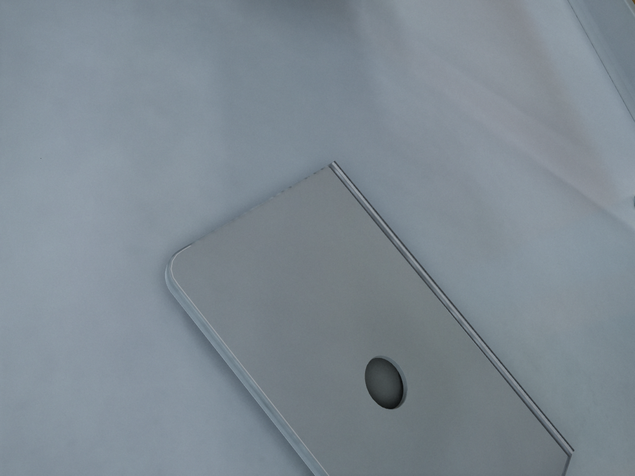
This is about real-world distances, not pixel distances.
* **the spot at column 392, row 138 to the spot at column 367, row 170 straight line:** 1.5 in
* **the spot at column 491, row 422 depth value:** 7.0 in
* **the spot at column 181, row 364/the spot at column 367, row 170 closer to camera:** the spot at column 181, row 364
